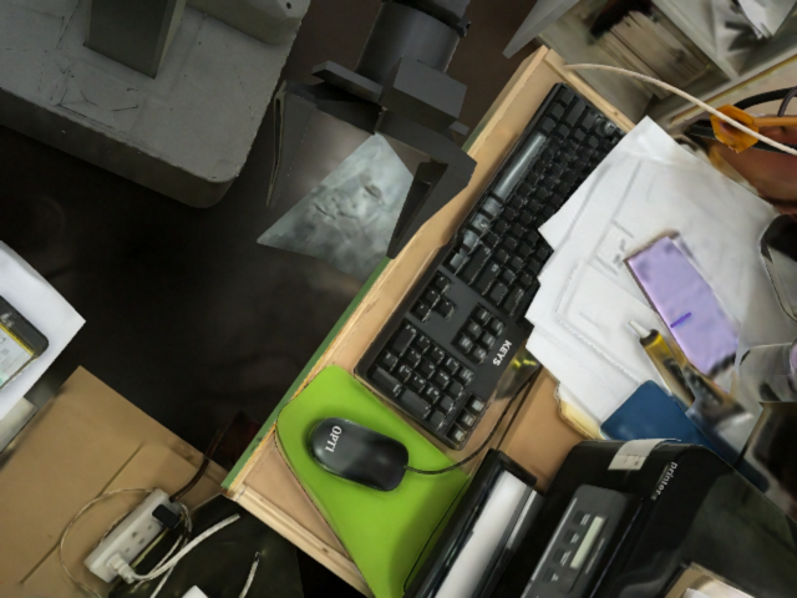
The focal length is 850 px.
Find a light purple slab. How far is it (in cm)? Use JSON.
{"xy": [669, 297], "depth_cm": 98.0}
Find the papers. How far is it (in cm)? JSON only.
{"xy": [628, 206], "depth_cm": 98.8}
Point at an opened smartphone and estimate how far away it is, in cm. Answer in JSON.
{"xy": [21, 333], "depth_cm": 82.8}
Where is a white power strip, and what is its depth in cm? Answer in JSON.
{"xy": [108, 569], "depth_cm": 99.9}
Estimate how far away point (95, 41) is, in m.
1.355
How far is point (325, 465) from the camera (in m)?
0.866
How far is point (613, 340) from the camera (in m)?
0.948
